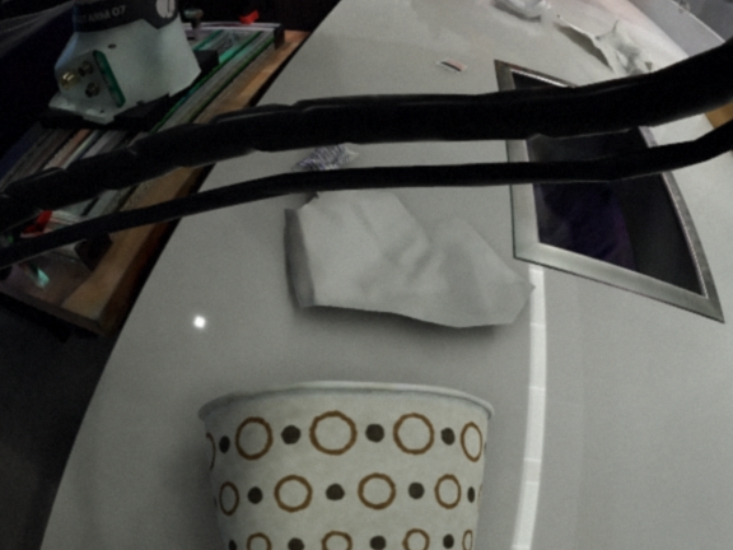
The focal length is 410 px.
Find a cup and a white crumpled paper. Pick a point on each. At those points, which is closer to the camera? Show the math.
Cup: pixel (392, 484), depth ≈ 11.3 cm
White crumpled paper: pixel (358, 232), depth ≈ 22.0 cm
Depths: 11.3 < 22.0
Answer: cup
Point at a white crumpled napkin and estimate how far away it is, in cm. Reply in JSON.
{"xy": [617, 50], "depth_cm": 40.1}
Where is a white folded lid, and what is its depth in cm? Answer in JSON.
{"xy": [510, 3], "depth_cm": 45.5}
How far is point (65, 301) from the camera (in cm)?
32.5
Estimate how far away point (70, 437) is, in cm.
98.0
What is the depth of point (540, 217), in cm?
57.6
